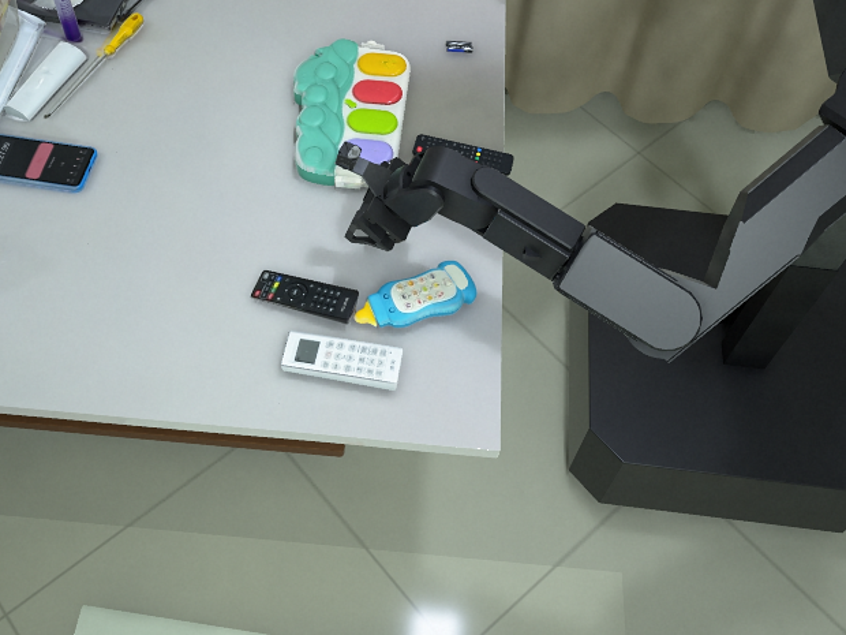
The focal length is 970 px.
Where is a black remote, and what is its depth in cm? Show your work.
Position in the image: (318, 292)
Edge pixels: (257, 281), (356, 308)
Apparent span = sqrt((356 - 257)^2 + (308 - 281)^2) = 103 px
True span: about 14.8 cm
Depth = focal length * true span / apparent span = 970 * 14.8 / 103 = 139.4 cm
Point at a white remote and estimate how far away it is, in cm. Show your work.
Position in the image: (373, 358)
Edge pixels: (284, 348), (399, 369)
Apparent span = sqrt((399 - 284)^2 + (369 - 348)^2) = 117 px
True span: about 15.4 cm
Depth = focal length * true span / apparent span = 970 * 15.4 / 117 = 127.7 cm
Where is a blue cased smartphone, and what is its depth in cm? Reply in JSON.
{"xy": [49, 165], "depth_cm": 144.8}
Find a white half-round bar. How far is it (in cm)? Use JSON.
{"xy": [40, 86], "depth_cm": 152.8}
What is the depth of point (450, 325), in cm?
132.3
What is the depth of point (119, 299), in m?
1.331
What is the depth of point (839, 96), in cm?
112.6
